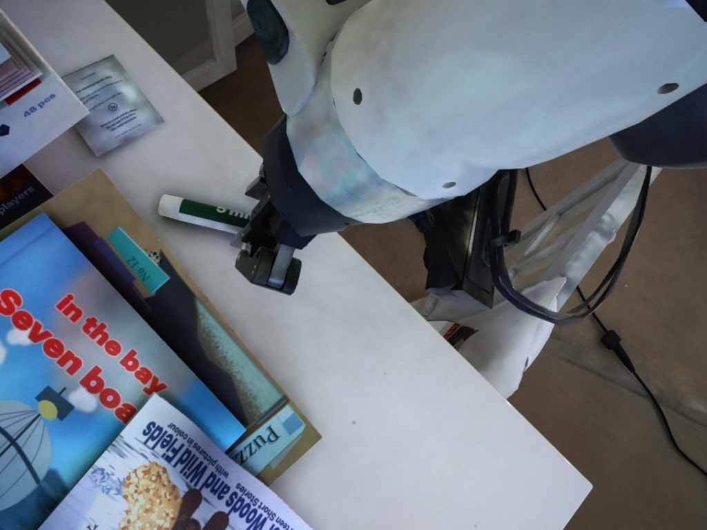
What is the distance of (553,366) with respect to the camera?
157.3 centimetres

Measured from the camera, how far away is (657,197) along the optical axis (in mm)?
1774

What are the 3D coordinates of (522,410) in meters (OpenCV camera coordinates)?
(0.483, 0.418, 1.532)

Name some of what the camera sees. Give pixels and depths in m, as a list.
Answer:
- wipe sachet [116, 103]: 0.446 m
- marker [232, 223]: 0.424 m

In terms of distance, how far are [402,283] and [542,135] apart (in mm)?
1420

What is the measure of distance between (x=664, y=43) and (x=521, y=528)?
39.4cm

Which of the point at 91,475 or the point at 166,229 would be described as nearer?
the point at 91,475

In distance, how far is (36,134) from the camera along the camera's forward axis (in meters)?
0.340

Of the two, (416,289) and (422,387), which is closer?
(422,387)

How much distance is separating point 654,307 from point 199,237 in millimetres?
1635

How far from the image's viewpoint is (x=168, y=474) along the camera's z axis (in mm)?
330

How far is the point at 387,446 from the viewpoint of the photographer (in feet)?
1.365

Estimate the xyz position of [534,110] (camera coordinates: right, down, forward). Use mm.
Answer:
(50, -43, 148)

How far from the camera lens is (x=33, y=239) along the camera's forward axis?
1.163 feet

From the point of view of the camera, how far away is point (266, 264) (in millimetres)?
315

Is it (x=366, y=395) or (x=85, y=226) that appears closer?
(x=85, y=226)

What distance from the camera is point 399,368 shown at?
43.3cm

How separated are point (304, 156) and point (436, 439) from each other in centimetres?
27.9
